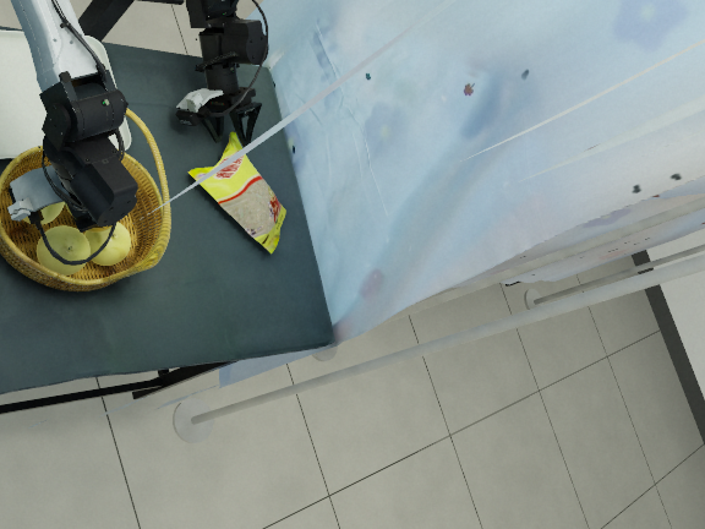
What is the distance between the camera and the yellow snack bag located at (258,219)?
Roughly 140 cm
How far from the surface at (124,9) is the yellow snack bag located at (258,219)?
Roughly 50 cm
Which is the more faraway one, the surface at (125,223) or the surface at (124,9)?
The surface at (124,9)
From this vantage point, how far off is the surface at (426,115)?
Roughly 130 cm
